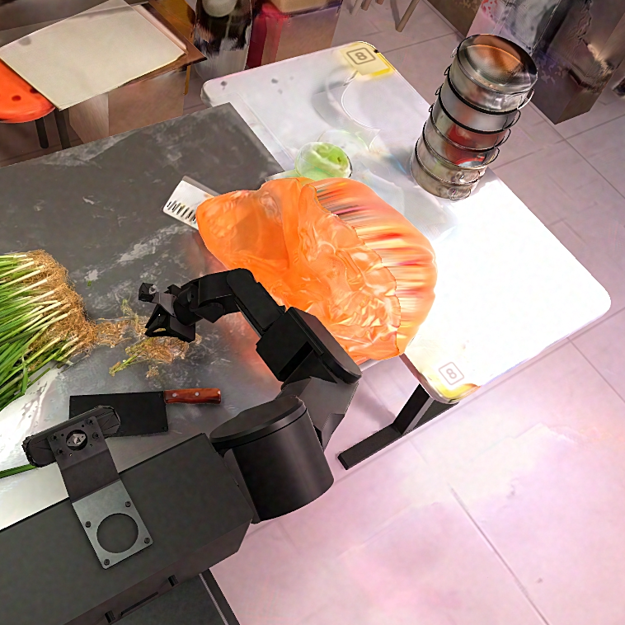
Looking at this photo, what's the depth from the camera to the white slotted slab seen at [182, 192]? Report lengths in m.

Roughly 1.75 metres.

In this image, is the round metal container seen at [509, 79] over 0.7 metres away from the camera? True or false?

True.

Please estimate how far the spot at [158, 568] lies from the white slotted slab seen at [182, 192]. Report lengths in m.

Roughly 1.14 metres.

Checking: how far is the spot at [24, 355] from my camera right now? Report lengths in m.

Roughly 1.41 metres.

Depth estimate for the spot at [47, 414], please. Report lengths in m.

Roughly 1.39 metres.

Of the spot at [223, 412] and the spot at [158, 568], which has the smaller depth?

The spot at [158, 568].

